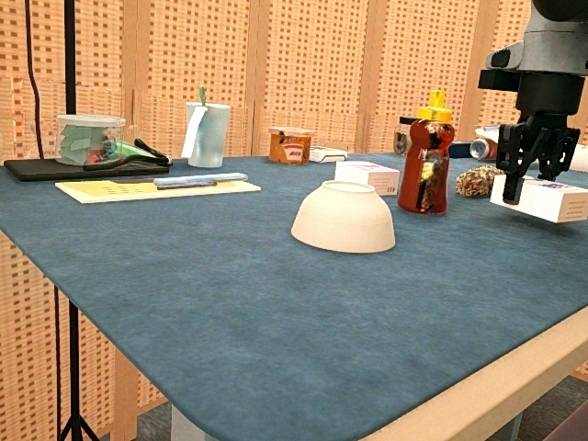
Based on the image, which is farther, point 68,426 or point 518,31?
point 518,31

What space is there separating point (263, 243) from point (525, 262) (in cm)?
27.0

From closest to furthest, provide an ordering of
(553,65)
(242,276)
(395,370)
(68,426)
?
(395,370) → (242,276) → (553,65) → (68,426)

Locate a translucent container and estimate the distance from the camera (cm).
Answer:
[205,150], 88.9 cm

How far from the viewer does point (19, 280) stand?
0.994 metres

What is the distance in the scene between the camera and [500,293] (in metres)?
0.441

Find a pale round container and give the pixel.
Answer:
(370, 219)

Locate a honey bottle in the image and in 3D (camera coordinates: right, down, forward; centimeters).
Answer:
[433,165], at (18.4, -7.2, 68.3)

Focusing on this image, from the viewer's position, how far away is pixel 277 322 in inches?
13.83

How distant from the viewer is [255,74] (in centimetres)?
139.3

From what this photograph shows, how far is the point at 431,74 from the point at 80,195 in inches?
54.20

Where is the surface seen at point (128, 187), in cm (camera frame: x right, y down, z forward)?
(-21.9, -4.3, 68.1)

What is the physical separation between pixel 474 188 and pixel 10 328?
89.7cm

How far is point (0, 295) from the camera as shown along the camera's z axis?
3.176ft

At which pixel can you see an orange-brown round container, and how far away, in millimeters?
(290, 152), 1006 millimeters

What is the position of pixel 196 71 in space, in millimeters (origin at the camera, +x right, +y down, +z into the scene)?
(-236, -359, 1243)

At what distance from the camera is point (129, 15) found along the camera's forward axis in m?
1.066

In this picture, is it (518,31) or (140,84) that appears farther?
(518,31)

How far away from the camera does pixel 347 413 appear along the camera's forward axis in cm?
26.1

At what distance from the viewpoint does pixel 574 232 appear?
0.674 m

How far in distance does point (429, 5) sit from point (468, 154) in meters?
0.572
